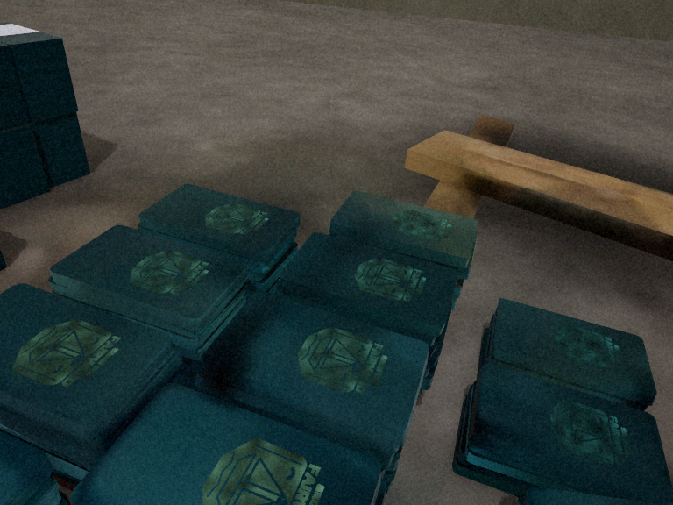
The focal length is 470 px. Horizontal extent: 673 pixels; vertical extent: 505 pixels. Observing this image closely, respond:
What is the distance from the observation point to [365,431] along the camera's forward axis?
181mm

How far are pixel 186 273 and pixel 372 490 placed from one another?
5.71 inches

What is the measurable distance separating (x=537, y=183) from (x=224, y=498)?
0.424m

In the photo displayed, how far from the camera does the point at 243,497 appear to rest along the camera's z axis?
5.91 inches

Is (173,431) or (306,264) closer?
(173,431)

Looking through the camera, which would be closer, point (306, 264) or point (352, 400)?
point (352, 400)

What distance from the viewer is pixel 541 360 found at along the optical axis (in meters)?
0.271

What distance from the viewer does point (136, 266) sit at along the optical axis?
0.811 feet

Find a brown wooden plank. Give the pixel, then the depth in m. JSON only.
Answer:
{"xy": [523, 174], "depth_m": 0.487}

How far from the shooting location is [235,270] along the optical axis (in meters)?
0.252

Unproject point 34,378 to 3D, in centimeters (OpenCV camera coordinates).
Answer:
(-11.8, 4.9, 18.4)

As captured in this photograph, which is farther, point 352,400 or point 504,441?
point 504,441

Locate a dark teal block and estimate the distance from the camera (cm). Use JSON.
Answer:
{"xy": [52, 76], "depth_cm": 42.2}

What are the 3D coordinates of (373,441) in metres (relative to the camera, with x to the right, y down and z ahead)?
(0.014, 0.073, 0.183)

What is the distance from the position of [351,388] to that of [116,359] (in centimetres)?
9.8

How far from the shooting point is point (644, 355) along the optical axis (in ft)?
0.924

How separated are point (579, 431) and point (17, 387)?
24.9 cm

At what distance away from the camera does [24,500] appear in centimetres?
15.3

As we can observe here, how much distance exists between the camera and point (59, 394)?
180 millimetres
